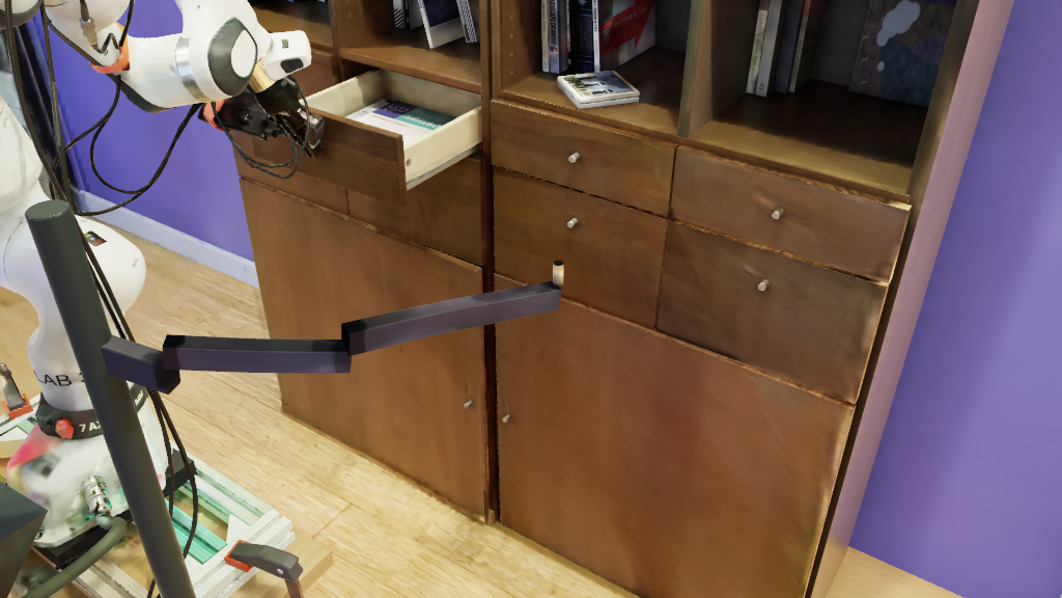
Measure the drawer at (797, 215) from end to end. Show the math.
True size ≈ 34.8 cm
Endpoints: (673, 182), (901, 244)
Apparent size = √((901 − 673)² + (244 − 182)²) = 236 px
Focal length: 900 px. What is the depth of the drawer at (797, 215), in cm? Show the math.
Depth = focal length × true size ÷ apparent size = 900 × 34.8 ÷ 236 = 132.7 cm
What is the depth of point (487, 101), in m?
1.560
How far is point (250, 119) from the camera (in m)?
1.305
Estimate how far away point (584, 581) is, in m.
2.014
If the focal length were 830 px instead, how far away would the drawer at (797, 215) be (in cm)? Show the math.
Depth = focal length × true size ÷ apparent size = 830 × 34.8 ÷ 236 = 122.4 cm
